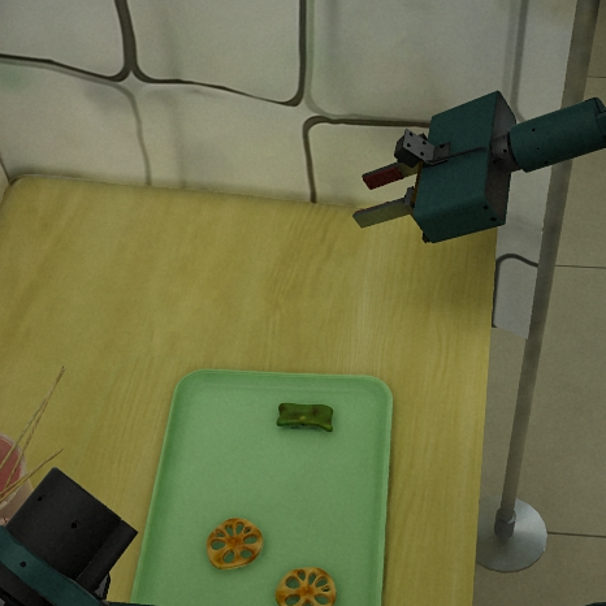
Measured in 3D, the distance from the point at <408, 533> to the point at <3, 343> is forty-nine centimetres.
Measured from the camera, the point at <3, 343> is one hundred twenty-seven centimetres away.
In camera coordinates, the point at <147, 204> has a depth of one hundred forty-one centimetres.
The depth at the point at <408, 533> is one hundred ten centimetres.
Seen from the camera, the point at <236, 228> lies at a depth of one hundred thirty-eight centimetres.
